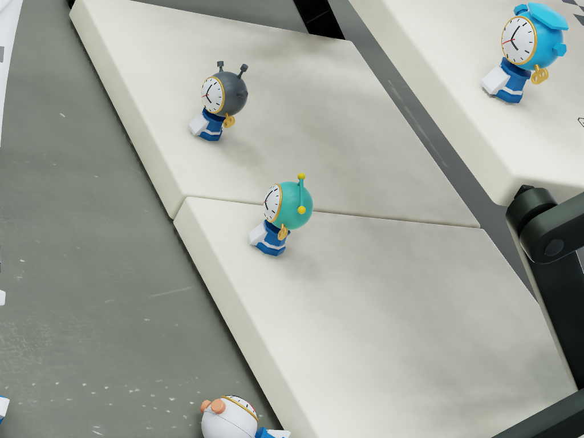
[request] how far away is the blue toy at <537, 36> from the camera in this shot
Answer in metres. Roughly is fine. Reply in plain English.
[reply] The distance from the camera to the blue toy at <537, 36> is 0.81 m.
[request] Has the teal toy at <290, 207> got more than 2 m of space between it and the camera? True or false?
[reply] False
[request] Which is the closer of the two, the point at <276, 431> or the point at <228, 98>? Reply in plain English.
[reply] Looking at the point at <276, 431> and the point at <228, 98>, what sits nearer the lens is the point at <276, 431>.
